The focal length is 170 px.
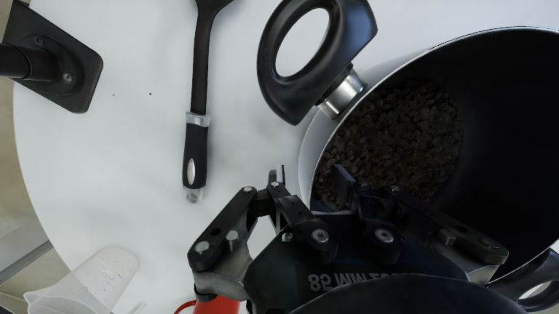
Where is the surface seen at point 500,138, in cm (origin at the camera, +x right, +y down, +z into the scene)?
(25.4, -2.1, 20.1)

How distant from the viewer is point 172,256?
0.960 feet

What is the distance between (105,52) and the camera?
0.624 ft

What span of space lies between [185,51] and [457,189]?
0.388m

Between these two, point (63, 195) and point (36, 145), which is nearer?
point (36, 145)

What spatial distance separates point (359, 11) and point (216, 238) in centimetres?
13.9

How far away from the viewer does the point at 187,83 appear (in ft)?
0.667

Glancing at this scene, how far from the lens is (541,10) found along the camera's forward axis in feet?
0.621

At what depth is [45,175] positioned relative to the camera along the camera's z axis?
23.7 cm

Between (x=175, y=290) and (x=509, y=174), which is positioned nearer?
(x=509, y=174)

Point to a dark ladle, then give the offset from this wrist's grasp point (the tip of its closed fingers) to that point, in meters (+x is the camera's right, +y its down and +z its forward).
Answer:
[192,157], offset (-0.128, -0.014, 0.033)

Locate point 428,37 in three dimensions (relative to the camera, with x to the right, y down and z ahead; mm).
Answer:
(166, -133, 195)

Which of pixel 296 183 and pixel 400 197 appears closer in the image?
pixel 400 197

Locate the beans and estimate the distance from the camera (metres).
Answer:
(442, 134), 0.224 metres

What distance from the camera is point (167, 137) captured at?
22.4cm

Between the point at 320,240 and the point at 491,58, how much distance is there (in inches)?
8.54

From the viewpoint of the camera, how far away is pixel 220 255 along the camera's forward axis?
0.255ft

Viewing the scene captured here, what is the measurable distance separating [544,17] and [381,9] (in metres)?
0.183

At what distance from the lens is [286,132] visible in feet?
0.744
